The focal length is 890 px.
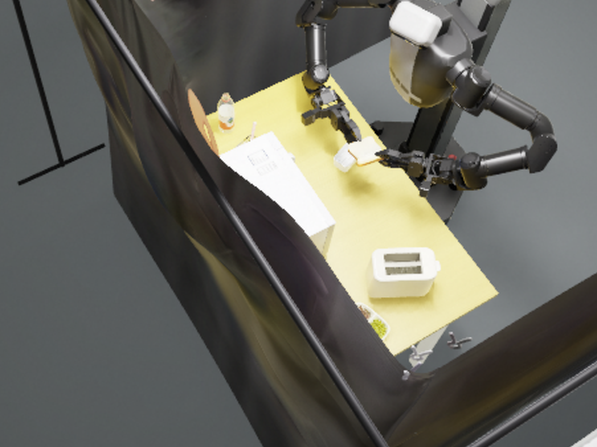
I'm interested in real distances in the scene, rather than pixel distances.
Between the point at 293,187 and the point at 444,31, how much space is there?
2.406 feet

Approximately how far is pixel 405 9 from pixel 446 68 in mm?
245

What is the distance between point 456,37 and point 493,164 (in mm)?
447

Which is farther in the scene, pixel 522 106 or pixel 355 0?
pixel 355 0

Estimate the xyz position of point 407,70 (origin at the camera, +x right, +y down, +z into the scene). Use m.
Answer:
(0.379, -0.534, 3.108)

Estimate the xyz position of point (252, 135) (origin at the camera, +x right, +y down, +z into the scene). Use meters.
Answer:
(-0.174, -0.331, 3.344)

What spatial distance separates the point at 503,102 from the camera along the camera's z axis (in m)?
2.950

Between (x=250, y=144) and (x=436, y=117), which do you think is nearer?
(x=250, y=144)

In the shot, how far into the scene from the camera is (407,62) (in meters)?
3.081

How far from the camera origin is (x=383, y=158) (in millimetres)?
3150

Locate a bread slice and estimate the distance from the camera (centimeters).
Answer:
(359, 151), 316.8 centimeters

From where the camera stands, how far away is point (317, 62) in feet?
10.802

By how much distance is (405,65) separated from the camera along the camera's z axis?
10.158ft

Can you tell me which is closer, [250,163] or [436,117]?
[250,163]

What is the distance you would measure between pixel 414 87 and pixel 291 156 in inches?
19.66

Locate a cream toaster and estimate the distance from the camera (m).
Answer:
[414,275], 3.081 m

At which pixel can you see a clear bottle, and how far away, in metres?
(228, 119), 3.375 metres

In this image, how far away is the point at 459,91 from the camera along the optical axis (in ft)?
9.803

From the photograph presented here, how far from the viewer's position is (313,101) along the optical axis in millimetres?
3308

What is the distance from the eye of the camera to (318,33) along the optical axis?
3.298 metres
